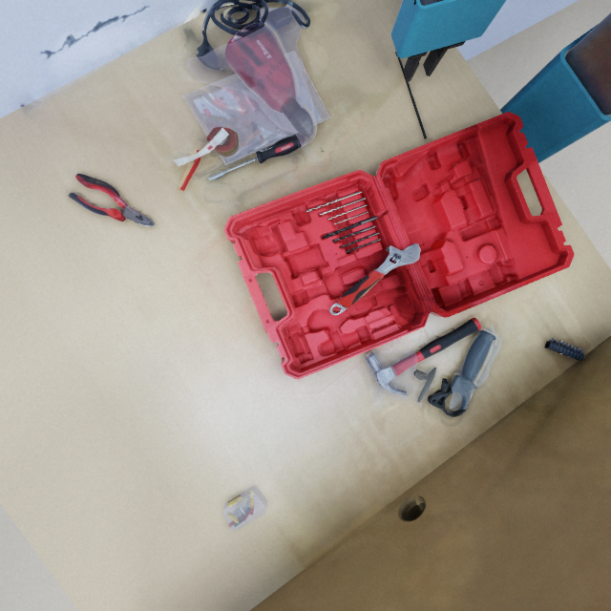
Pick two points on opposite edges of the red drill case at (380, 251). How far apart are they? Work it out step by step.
Actual span: about 56.7 cm
Edges: (253, 302), (546, 185)
Span in pixels = sqrt((546 - 253)^2 + (302 - 185)^2) = 315 px
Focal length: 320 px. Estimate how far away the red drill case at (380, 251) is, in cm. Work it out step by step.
Distance = focal length * actual span / span in pixels = 320 * 56.7 / 315 = 57.6 cm
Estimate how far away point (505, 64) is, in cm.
140.7
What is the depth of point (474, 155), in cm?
59.9
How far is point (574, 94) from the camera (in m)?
0.545
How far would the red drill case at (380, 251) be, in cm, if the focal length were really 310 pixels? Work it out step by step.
Distance = focal length * actual span / span in pixels = 310 * 56.7 / 315 = 55.8 cm
